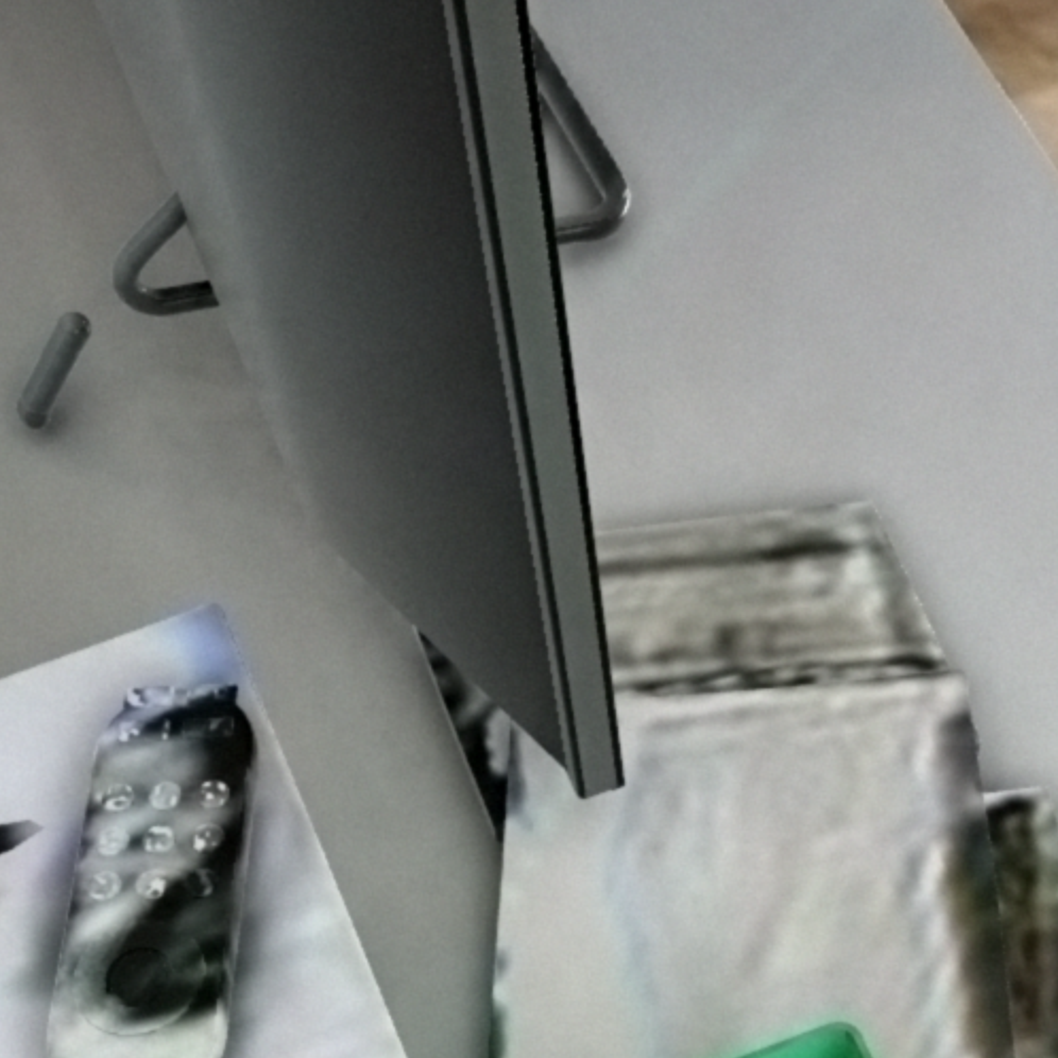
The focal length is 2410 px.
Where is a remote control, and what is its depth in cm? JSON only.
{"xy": [162, 997], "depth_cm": 52.6}
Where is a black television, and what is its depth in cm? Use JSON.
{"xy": [419, 419], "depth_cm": 60.7}
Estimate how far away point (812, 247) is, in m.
0.870
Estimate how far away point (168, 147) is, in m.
0.733
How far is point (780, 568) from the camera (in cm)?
78.2
